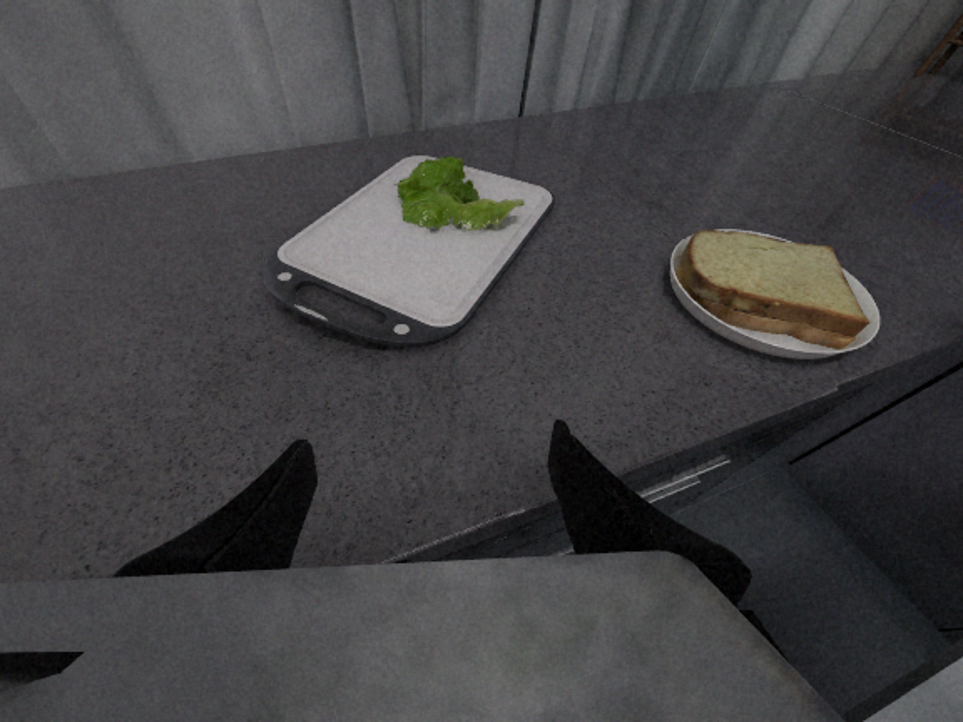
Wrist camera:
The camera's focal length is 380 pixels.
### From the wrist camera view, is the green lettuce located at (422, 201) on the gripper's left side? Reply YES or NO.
YES

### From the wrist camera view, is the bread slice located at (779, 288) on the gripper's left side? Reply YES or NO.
NO

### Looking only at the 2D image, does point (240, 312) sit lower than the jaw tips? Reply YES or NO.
NO

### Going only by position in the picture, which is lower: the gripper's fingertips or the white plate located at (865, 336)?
the gripper's fingertips

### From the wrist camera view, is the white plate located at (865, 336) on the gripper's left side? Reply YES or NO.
NO

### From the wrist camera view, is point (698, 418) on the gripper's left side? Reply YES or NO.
NO

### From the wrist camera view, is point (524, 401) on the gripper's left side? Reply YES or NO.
NO

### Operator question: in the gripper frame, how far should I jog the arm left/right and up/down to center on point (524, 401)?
6.9 cm right, 6.2 cm down

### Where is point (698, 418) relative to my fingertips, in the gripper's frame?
20.6 cm right, 6.9 cm down, 12.7 cm forward

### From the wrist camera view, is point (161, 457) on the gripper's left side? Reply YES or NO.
YES

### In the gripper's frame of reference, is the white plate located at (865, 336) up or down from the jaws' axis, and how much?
2.2 cm down

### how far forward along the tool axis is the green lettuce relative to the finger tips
38.5 cm

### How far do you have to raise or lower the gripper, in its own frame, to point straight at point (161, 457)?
8.2 cm down

